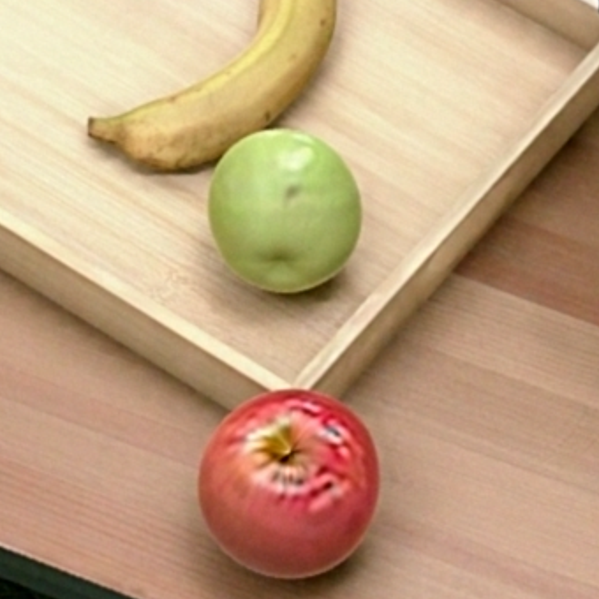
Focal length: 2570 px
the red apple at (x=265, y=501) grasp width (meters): 0.076
